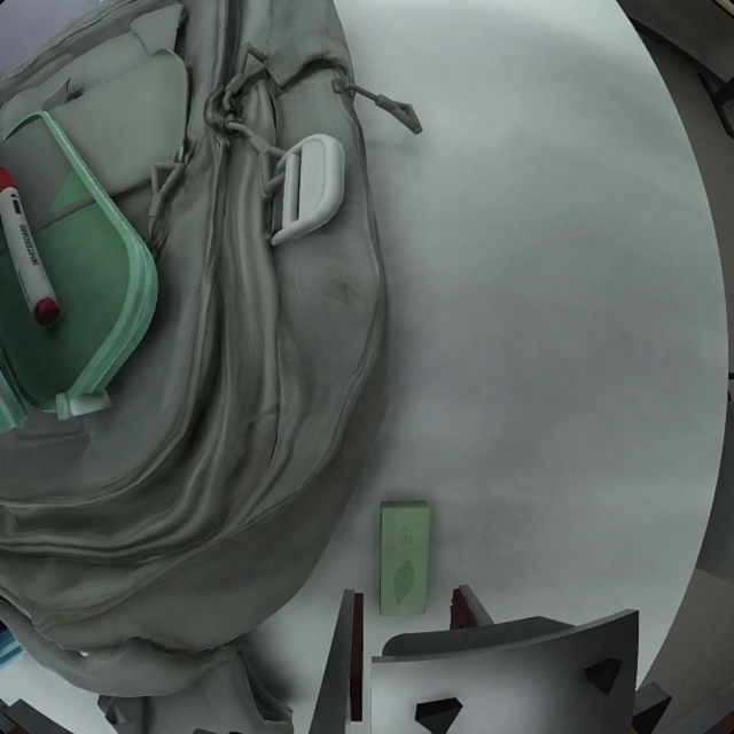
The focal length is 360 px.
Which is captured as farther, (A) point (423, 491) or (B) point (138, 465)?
(A) point (423, 491)

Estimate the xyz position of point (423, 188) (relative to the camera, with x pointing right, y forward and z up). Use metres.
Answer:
(0.028, 0.161, 0.089)

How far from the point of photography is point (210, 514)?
107mm

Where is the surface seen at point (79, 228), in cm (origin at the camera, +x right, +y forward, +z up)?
(-14.0, 12.4, 6.7)

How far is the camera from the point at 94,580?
3.33 inches

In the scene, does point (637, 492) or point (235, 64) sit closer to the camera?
point (235, 64)

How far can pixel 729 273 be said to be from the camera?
36.65 inches

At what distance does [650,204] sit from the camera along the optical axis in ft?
0.53

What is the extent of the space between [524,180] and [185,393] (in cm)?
18.9

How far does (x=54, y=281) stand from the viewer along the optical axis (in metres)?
0.12

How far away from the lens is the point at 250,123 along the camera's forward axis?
0.12 m

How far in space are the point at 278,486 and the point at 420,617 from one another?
111 millimetres

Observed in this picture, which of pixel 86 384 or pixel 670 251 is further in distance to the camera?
pixel 670 251

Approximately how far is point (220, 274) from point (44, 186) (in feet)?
0.50

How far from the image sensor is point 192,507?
104 millimetres

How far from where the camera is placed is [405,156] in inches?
6.40

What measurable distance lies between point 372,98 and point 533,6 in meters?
0.28

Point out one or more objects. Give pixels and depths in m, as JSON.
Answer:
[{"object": "green eraser", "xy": [398, 523], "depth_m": 0.136}, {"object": "red-capped white marker", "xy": [32, 270], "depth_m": 0.109}, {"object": "green pencil case", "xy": [103, 258], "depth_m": 0.123}]
